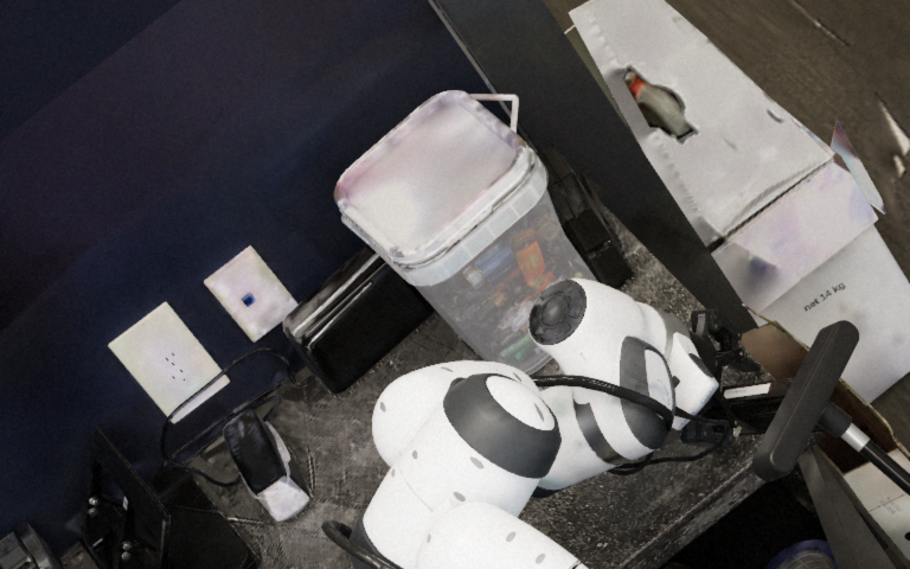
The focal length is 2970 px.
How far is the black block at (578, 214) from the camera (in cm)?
343.3
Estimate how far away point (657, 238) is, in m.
3.697
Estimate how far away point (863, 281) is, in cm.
419.2
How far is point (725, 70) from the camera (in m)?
4.283
